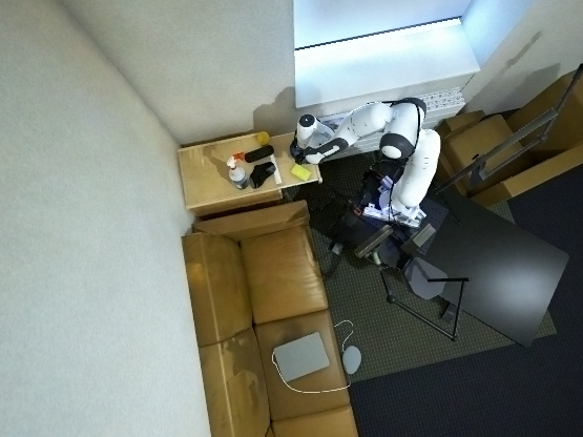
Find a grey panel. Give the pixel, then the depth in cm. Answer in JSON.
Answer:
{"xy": [423, 289], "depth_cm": 137.6}

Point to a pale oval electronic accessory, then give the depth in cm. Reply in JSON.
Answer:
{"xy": [354, 358], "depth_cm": 203.1}

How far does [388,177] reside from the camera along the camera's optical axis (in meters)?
1.566

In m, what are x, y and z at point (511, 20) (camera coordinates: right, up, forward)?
(1.187, 1.064, 1.491)

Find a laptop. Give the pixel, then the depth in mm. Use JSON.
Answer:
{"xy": [313, 356], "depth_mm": 1633}

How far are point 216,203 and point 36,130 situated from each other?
0.950m

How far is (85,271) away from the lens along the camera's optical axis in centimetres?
74.6

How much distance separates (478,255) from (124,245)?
1727 mm

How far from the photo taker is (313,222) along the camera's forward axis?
233.0cm

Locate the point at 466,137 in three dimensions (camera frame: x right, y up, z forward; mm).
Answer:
(1296, 595, 1999)

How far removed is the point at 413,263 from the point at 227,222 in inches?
42.37

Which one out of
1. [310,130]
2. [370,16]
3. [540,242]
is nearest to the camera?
[310,130]

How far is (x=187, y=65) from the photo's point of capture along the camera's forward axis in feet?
4.207

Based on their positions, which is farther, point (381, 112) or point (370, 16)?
point (370, 16)

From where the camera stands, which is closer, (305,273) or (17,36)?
(17,36)

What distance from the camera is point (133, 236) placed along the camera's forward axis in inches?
40.18

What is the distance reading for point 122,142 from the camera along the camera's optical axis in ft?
3.650

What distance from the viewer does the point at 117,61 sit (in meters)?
1.191

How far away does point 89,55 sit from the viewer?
1.042 m

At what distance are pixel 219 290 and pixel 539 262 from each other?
70.28 inches
